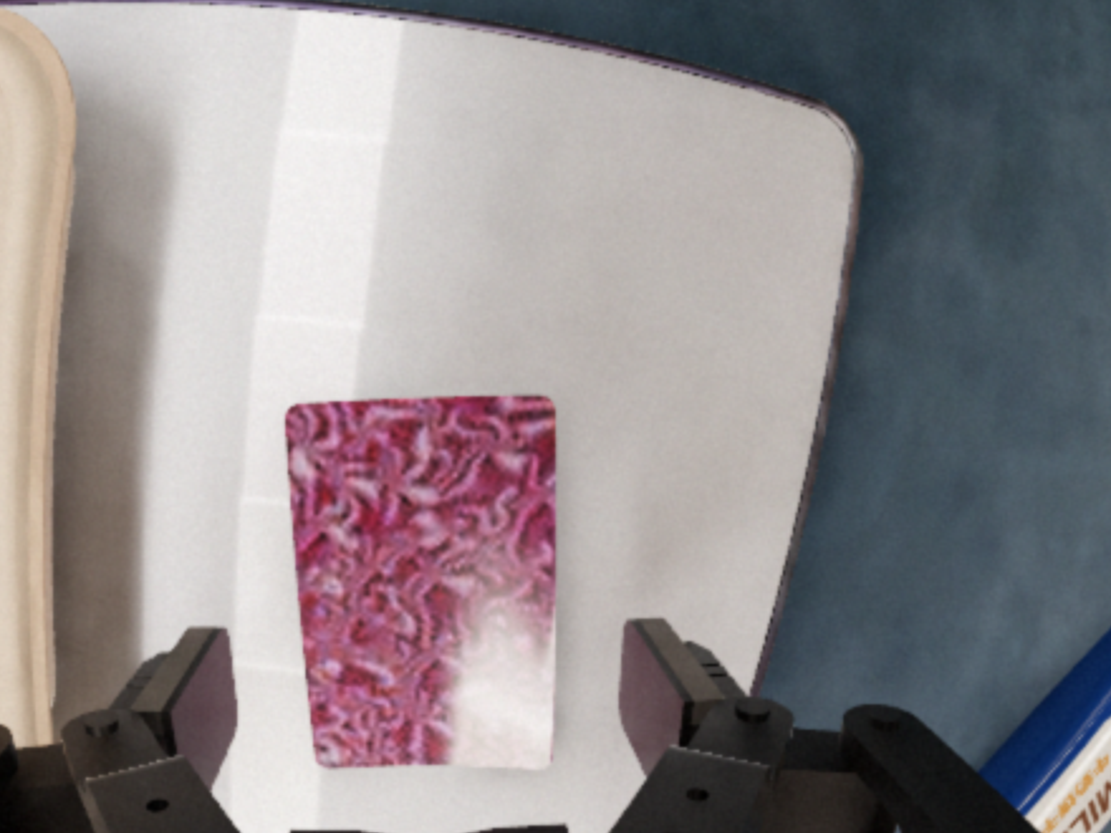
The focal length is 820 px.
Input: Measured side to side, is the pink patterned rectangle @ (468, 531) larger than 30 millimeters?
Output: Yes.
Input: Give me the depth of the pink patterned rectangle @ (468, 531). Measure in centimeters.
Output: 17.8 centimeters or so.
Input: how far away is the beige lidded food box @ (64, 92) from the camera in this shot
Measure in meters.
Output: The camera is 0.117 meters from the beige lidded food box @ (64, 92).
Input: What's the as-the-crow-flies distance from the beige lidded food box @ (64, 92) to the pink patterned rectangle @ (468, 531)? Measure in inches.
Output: 4.7 inches
